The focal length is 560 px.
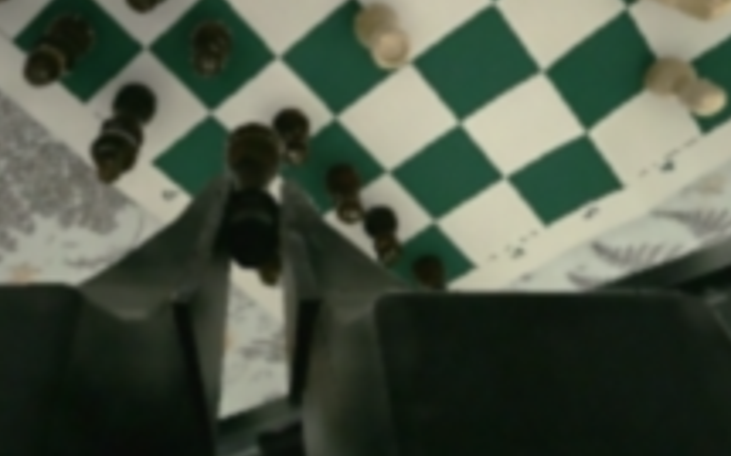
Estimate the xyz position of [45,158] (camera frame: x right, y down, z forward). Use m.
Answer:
(-0.143, -0.031, 0.221)

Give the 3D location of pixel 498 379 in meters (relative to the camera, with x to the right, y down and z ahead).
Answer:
(0.007, 0.008, 0.037)

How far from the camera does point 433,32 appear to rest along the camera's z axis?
0.217m

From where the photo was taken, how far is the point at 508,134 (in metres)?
0.253

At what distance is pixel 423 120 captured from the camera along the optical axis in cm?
24.2

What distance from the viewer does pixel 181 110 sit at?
0.216m

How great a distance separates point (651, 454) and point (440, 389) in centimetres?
1.1

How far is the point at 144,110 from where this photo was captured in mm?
199

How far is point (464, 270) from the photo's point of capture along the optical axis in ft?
0.982

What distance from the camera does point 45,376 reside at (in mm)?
31

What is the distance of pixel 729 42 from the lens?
0.804ft

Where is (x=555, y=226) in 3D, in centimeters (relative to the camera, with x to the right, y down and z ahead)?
(8.3, -0.6, 29.0)

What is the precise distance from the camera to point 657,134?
0.874 ft
